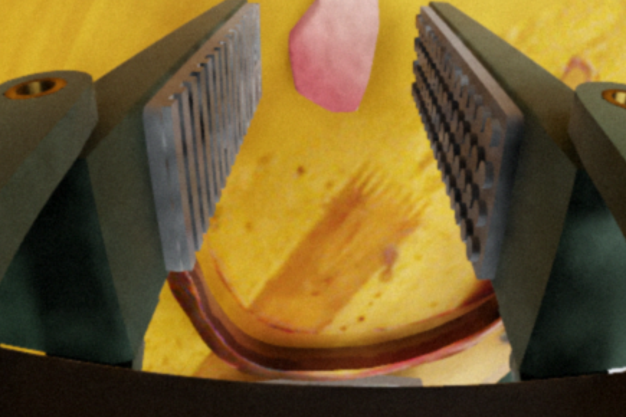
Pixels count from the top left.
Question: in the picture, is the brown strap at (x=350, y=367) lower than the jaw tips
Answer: yes

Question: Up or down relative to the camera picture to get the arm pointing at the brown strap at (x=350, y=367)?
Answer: down

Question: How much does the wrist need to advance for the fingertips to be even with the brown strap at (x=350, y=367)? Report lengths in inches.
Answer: 0.9

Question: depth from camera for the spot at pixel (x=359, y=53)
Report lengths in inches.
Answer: 5.7

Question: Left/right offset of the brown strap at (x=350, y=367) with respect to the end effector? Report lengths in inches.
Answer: 0.3 to the right

